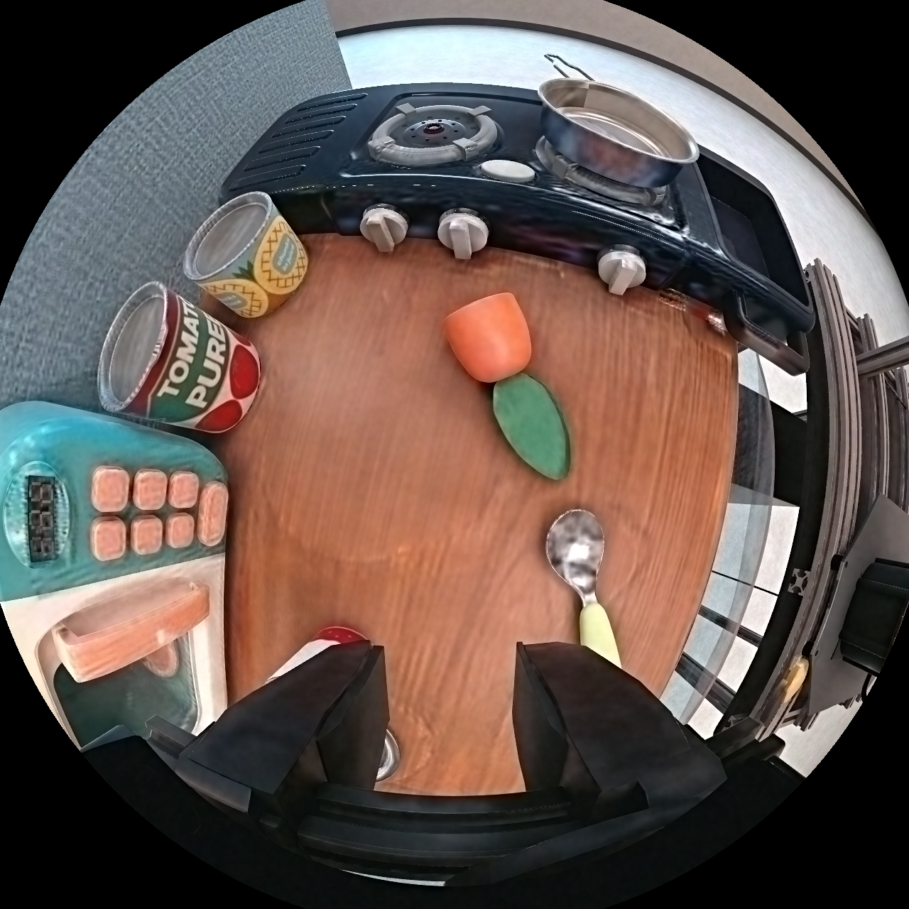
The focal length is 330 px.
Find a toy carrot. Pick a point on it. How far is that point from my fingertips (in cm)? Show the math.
Where the fingertips would meet: at (448, 685), depth ≈ 6.3 cm
Toy carrot: at (493, 342), depth ≈ 13.3 cm
Ahead = object depth − fingertip depth = 13.3 − 6.3 = 7.0 cm
Right of the fingertips ≈ 1.8 cm
Down from the fingertips ≈ -10.0 cm
Distance = √(ahead² + right² + down²) = √(7.0² + 1.8² + (-10.0)²) = 12.3 cm
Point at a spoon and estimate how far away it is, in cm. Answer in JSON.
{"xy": [572, 537], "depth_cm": 15.5}
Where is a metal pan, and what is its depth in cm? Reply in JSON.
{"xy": [617, 145], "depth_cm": 9.4}
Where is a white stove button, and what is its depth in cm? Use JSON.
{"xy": [495, 172], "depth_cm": 13.1}
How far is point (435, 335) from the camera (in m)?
0.171
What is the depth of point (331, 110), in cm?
14.7
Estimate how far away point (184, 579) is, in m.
0.128
